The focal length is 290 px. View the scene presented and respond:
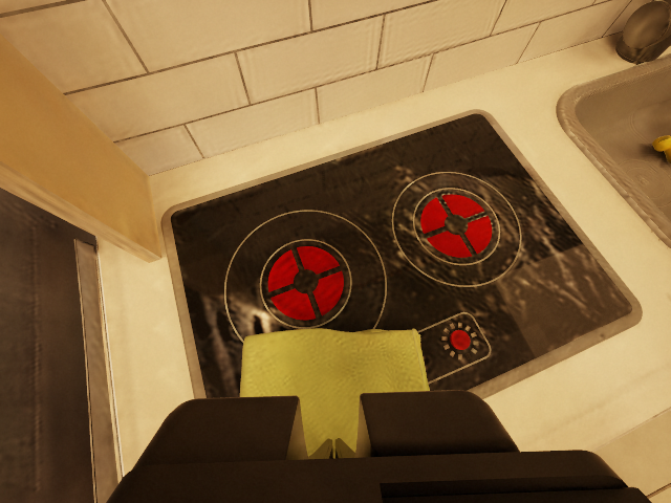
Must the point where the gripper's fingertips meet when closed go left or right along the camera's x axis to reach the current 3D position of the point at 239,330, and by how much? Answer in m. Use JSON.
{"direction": "left", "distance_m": 0.060}

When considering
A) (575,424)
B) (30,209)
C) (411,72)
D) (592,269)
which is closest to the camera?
(575,424)

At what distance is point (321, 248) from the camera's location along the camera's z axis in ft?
0.65

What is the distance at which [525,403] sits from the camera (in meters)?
0.17

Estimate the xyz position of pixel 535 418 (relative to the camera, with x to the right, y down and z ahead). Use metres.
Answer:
(0.115, 0.096, 0.164)

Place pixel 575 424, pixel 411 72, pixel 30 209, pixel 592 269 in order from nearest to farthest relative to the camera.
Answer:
pixel 575 424, pixel 592 269, pixel 411 72, pixel 30 209

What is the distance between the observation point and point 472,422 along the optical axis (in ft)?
0.13

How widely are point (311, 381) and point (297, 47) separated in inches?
8.03

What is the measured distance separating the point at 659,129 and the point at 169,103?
1.656 feet

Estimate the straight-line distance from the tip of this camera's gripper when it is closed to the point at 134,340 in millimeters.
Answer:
140

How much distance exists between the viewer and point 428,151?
228 millimetres

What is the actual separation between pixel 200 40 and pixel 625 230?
0.31 metres

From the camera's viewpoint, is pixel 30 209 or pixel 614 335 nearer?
pixel 614 335

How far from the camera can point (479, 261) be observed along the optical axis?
0.638ft

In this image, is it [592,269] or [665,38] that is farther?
[665,38]

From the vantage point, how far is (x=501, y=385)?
0.546 ft

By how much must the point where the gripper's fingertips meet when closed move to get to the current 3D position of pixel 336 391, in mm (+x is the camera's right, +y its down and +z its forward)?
(1, -17, 20)

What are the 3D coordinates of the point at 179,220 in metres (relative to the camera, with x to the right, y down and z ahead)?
(-0.113, -0.022, 0.207)

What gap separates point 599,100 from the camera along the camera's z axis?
26.6cm

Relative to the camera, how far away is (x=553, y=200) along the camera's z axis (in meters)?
0.21

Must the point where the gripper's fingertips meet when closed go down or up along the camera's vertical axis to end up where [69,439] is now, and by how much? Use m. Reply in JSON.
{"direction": "down", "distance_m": 0.072}

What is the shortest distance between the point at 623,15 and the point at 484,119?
0.18 meters

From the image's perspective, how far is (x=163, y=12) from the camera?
0.14 m

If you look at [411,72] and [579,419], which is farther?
[411,72]

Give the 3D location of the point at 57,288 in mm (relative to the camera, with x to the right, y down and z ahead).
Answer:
(-287, 38, 294)

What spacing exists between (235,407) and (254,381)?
124 millimetres

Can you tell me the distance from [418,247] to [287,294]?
9.5 centimetres
